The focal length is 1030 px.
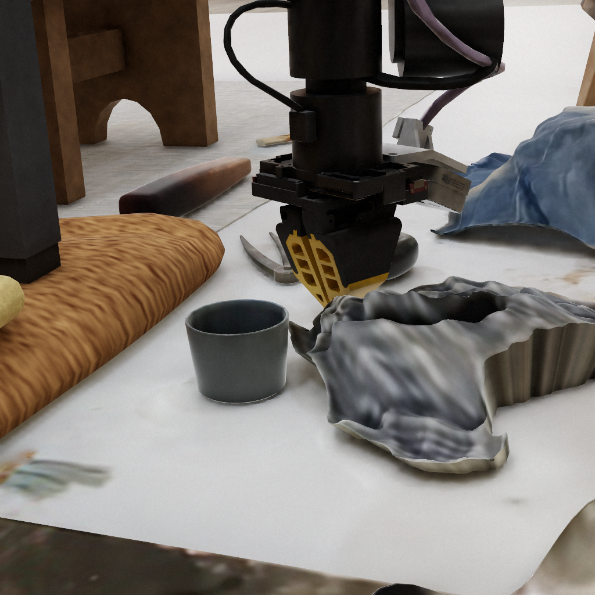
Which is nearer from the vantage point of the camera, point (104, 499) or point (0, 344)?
point (104, 499)

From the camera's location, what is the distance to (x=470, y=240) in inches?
33.95

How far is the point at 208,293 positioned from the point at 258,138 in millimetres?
610

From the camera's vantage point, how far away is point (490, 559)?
0.425m

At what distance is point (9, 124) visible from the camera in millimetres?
613

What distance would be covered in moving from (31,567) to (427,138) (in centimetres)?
41.3

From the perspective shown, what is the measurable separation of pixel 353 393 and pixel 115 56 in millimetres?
843

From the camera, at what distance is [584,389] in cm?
57.6

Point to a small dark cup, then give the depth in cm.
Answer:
(236, 348), 56.1 cm

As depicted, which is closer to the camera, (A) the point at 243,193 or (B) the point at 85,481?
(B) the point at 85,481

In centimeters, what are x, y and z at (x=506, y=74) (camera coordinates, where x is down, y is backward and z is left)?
(-39.7, -182.4, -37.3)

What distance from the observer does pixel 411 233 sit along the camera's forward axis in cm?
89.1

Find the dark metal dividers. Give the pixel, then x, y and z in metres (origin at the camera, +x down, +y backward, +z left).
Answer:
[264,263], at (-0.027, -0.805, 0.026)

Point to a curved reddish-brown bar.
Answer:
(186, 199)

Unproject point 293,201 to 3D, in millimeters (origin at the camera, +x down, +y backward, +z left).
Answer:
(-60, -638, 2)

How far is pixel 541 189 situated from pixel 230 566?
0.513 m

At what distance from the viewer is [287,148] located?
1266 millimetres

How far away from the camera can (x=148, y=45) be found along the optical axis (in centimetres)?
127.3

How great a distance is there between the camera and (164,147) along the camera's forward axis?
130.9 cm

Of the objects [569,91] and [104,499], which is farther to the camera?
[569,91]
